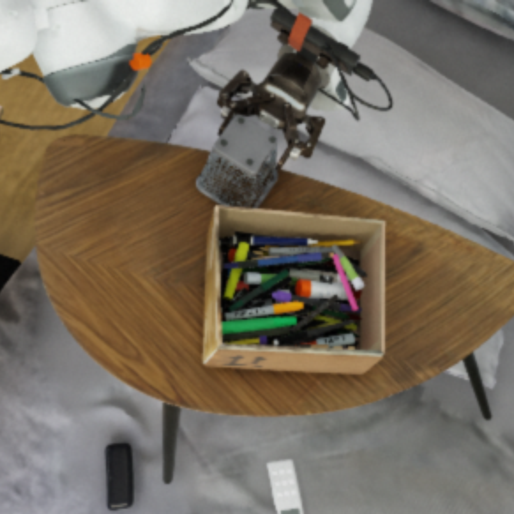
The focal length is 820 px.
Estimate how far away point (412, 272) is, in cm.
126.4
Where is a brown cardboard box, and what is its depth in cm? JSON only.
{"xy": [371, 237], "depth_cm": 120.2}
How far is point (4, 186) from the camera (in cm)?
220.9
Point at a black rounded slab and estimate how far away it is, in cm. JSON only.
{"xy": [115, 488], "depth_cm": 151.7}
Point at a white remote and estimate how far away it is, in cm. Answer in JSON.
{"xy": [288, 509], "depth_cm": 160.5}
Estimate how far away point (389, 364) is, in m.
1.209
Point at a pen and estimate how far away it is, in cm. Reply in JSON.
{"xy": [313, 258], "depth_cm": 115.6}
